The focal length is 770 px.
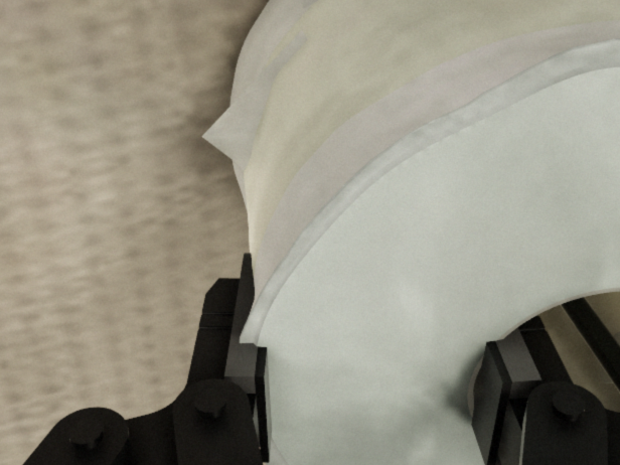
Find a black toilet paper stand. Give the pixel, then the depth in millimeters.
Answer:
(613, 354), 158 millimeters

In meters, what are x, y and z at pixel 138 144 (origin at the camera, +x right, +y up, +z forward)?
(-0.047, 0.024, 0.213)

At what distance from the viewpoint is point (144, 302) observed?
24.5cm

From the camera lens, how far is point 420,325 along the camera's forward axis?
0.427 feet

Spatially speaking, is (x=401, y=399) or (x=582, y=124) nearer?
(x=582, y=124)

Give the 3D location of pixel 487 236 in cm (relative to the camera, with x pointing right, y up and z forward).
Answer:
(2.8, -0.1, 12.1)

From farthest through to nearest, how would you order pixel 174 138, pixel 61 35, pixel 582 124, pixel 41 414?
pixel 41 414
pixel 174 138
pixel 61 35
pixel 582 124

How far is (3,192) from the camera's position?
0.697 ft

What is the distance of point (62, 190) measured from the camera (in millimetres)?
216

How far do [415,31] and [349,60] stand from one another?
0.044 ft

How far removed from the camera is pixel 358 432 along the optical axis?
0.479 feet

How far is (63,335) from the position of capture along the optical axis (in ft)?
0.804

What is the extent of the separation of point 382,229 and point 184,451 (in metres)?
0.045

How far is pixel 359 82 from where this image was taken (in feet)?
0.447

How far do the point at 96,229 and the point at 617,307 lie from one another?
0.471 feet

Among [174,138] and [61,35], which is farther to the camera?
[174,138]

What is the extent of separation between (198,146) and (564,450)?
13.8 cm

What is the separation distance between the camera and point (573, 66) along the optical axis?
4.29 inches
